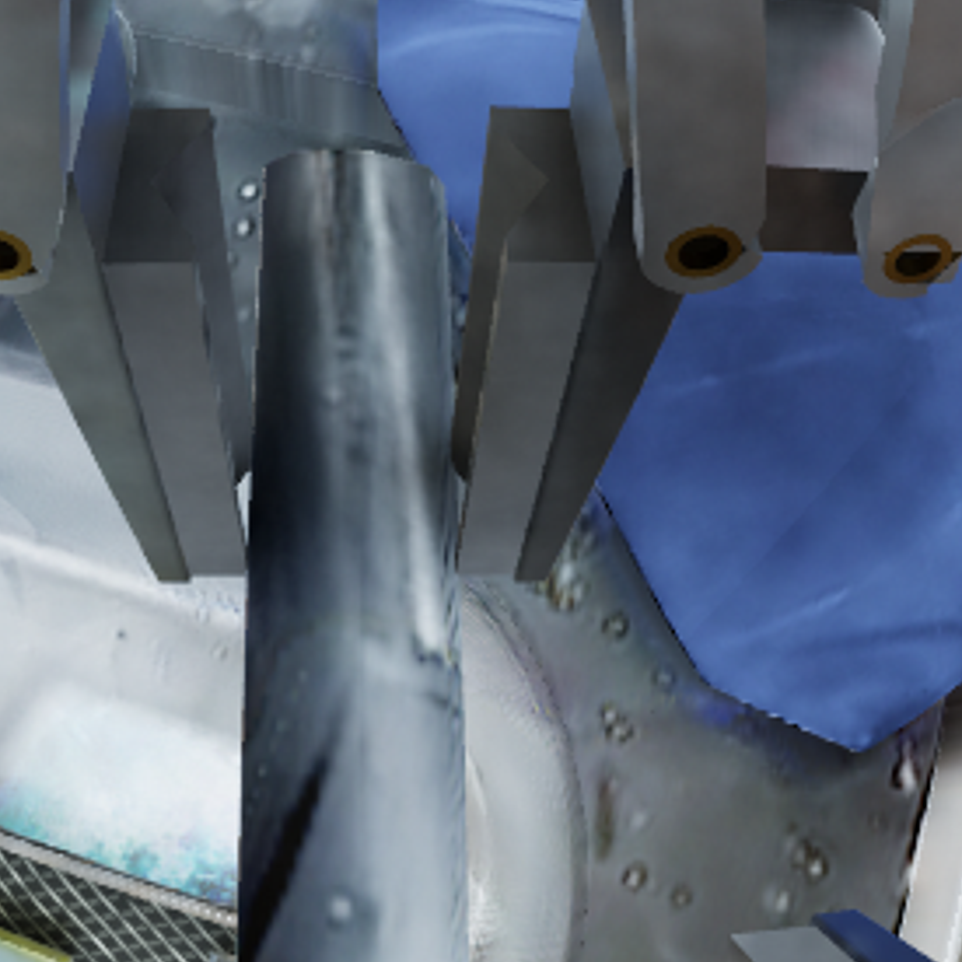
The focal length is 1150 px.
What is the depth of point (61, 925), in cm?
36.6
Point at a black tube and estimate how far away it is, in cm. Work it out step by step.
Location: (320, 680)
Opposite edges: (245, 652), (461, 652)
Apparent span = 461 - 245 = 216 px
Real span ≈ 2.7 cm
Distance = focal length · real span / apparent span = 1150 · 2.7 / 216 = 14.4 cm
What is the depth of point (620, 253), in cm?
9.2
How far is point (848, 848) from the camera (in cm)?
21.2
